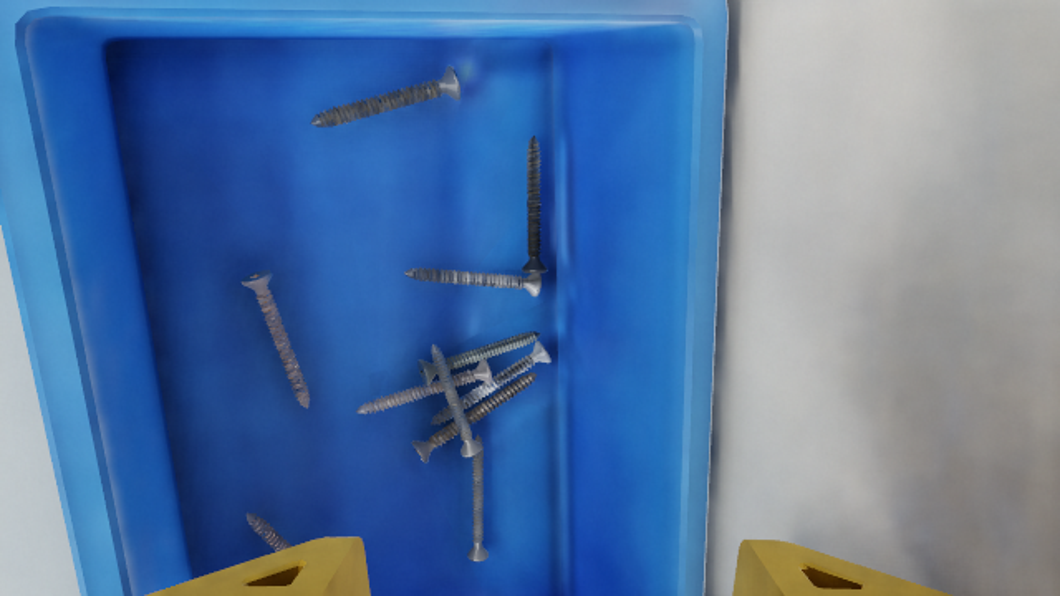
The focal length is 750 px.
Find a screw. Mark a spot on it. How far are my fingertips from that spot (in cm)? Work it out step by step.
Where the fingertips would meet: pixel (551, 564), depth ≈ 9.0 cm
Screw: pixel (418, 394), depth ≈ 16.0 cm
Ahead = object depth - fingertip depth = 16.0 - 9.0 = 7.0 cm
Right of the fingertips ≈ -2.6 cm
Down from the fingertips ≈ -1.1 cm
Straight-line distance = √(ahead² + right² + down²) = √(7.0² + (-2.6)² + (-1.1)²) = 7.5 cm
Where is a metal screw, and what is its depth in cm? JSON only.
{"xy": [323, 120], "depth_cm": 14.0}
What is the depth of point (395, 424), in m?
0.163
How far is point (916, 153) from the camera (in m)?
0.089
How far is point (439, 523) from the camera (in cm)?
17.3
